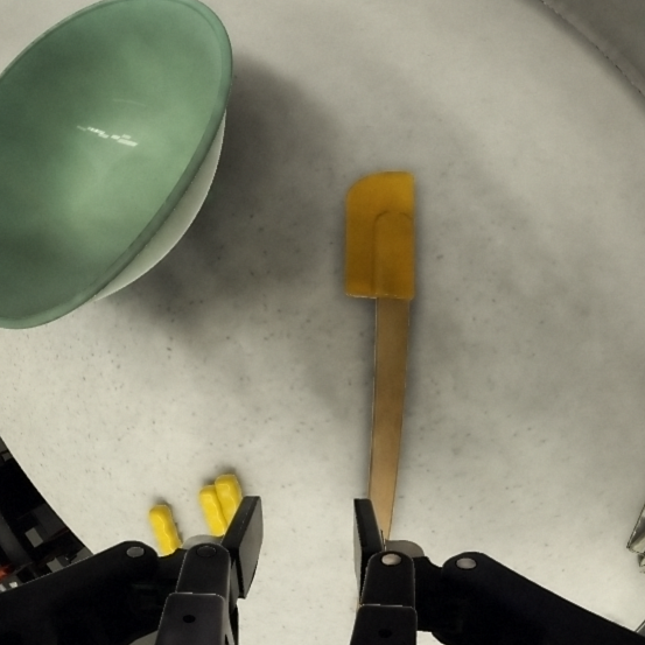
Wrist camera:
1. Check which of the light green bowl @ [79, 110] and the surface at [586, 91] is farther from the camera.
the surface at [586, 91]
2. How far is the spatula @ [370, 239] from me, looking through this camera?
0.18 m
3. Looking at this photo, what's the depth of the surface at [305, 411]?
0.18 m
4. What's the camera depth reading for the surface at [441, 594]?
0.06 m
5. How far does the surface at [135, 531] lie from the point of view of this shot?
0.18 m
